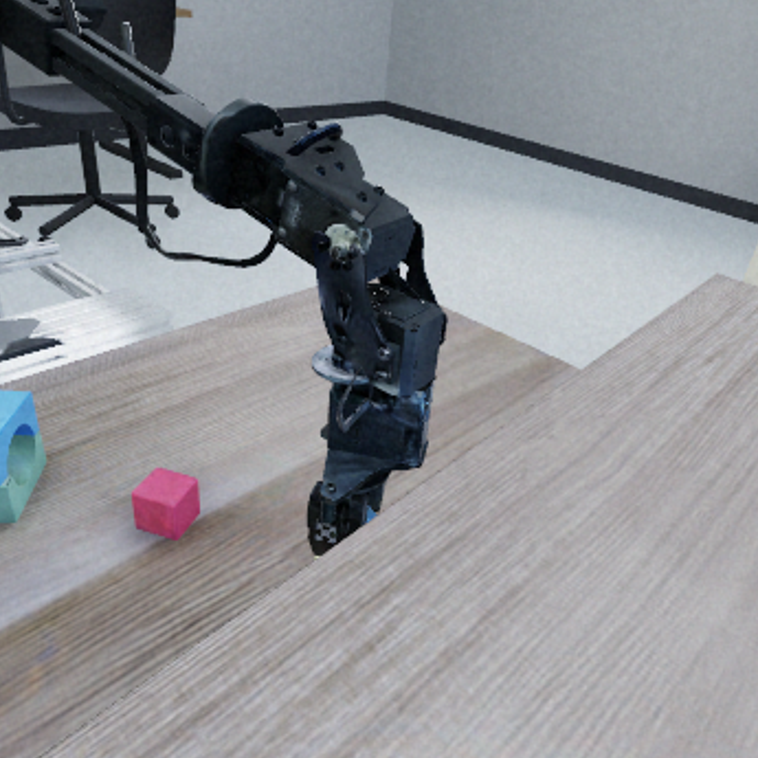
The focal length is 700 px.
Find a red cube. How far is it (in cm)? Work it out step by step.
Position in the image: (152, 497)
Endpoints: (132, 493), (199, 513)
Apparent size = sqrt((199 - 132)^2 + (513 - 493)^2) = 70 px
Real size: about 4.4 cm
Depth = focal length * real size / apparent size = 700 * 4.4 / 70 = 44.0 cm
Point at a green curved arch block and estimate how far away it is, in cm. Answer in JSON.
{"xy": [18, 471], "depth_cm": 45.2}
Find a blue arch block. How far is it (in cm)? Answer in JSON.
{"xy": [3, 418], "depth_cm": 41.8}
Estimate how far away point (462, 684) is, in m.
0.216
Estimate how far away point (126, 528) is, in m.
0.437
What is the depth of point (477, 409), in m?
0.602
